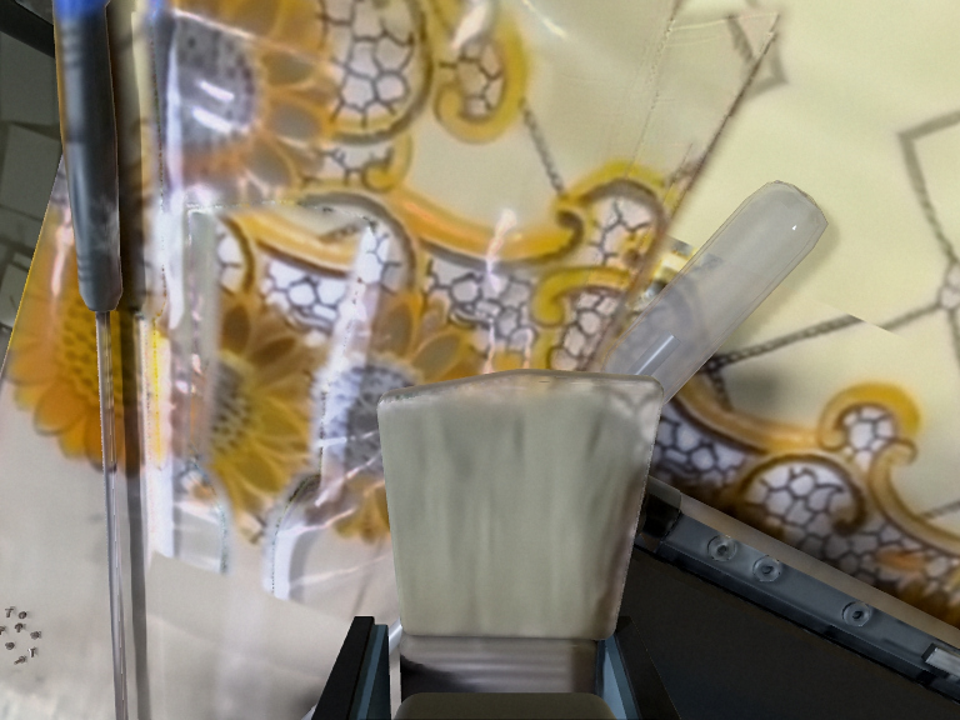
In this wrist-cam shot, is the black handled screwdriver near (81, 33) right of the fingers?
no
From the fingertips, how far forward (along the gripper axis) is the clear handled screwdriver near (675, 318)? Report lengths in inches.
2.2 inches
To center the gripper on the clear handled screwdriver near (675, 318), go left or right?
right
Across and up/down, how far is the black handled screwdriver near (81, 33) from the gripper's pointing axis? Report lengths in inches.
4.1 inches left; 5.6 inches up
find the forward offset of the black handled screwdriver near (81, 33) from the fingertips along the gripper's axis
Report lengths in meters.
0.066 meters
